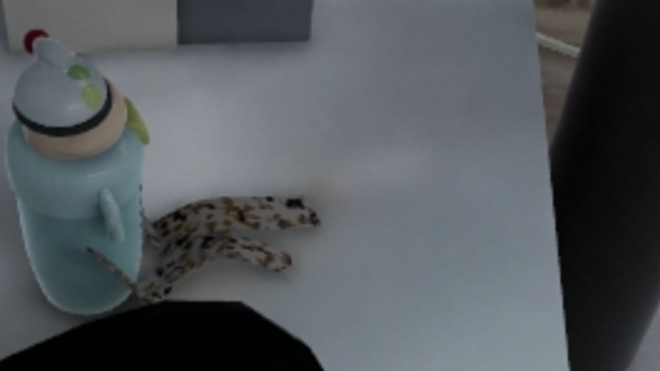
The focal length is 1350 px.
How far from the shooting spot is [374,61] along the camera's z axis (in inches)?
45.74

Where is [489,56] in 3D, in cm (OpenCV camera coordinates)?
(13.9, -11.3, 117.7)

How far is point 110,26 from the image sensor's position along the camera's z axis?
3.675 feet

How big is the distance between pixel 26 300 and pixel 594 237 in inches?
23.74

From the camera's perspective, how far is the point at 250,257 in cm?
98.9

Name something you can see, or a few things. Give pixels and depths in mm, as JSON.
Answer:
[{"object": "pale blue bottle", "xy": [85, 135], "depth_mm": 835}]

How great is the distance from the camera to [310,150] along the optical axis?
3.577ft

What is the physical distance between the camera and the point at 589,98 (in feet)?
4.079

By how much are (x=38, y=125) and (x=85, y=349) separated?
0.150m

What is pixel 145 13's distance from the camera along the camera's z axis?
111.4cm

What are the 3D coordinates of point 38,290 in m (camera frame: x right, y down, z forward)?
(-0.210, 0.076, 0.984)

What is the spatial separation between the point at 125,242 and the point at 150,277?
7.6cm

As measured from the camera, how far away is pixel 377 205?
41.69 inches

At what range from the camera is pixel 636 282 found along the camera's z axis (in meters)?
1.382
